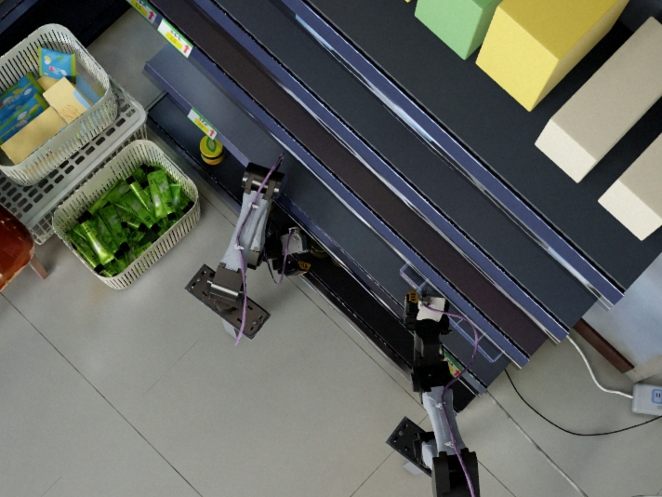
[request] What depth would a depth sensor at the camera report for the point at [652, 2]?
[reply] Around 1.65 m.
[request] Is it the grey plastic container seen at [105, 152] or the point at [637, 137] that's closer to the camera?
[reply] The point at [637, 137].
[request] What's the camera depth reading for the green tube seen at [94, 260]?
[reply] Around 3.27 m.
